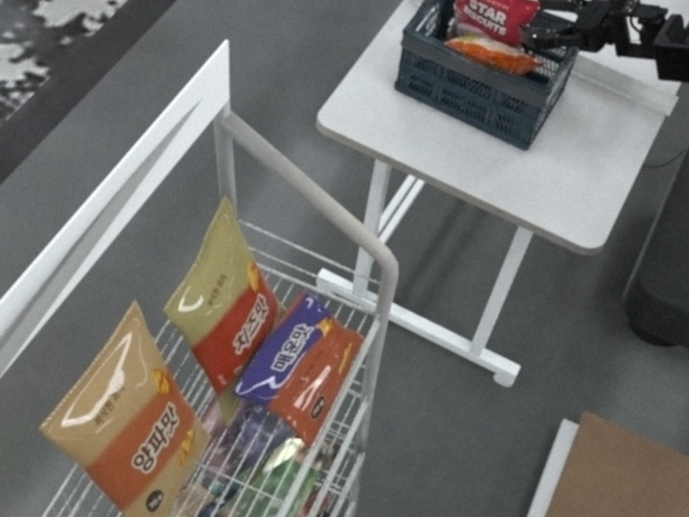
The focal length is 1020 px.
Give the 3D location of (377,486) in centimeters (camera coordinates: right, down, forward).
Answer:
(7.7, 53.0, 236.9)

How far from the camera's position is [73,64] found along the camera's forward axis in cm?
303.1

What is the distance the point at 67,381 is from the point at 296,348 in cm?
121.4

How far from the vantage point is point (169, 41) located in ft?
10.233

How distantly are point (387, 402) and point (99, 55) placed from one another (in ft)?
4.539

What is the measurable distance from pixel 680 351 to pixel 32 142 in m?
1.841

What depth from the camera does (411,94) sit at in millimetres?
2031

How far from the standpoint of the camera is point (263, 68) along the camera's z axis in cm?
308.9

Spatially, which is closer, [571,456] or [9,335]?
[9,335]

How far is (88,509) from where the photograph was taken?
2281 millimetres

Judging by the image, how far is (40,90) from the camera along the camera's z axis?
2964 mm

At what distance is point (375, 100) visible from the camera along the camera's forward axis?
2.033m

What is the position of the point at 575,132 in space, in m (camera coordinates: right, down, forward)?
(0.458, -0.250, 2.030)

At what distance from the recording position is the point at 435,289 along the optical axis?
8.837ft

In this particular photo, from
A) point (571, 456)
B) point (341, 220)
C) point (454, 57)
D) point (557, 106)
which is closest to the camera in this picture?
point (341, 220)

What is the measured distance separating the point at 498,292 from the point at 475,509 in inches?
20.30

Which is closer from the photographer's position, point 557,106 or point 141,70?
point 557,106
